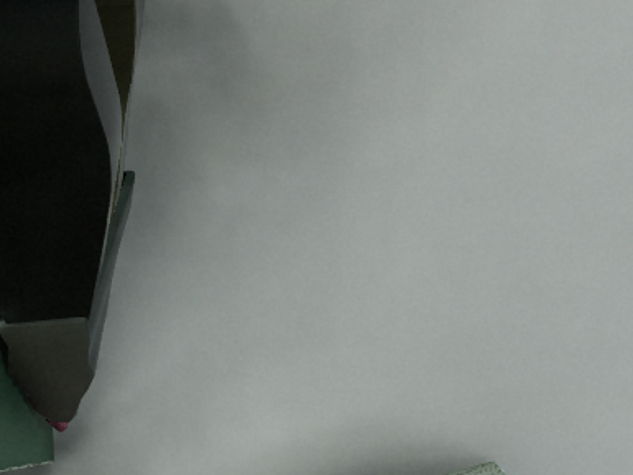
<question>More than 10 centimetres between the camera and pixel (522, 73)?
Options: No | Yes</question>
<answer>Yes</answer>
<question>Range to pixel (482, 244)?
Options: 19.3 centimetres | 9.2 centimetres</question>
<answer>19.3 centimetres</answer>
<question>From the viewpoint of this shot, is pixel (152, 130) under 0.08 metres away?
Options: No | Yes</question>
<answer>No</answer>
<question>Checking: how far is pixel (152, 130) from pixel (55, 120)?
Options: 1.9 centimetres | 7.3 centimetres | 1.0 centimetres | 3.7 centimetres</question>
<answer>7.3 centimetres</answer>
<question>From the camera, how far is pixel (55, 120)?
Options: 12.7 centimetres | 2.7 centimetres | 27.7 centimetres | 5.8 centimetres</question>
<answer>12.7 centimetres</answer>
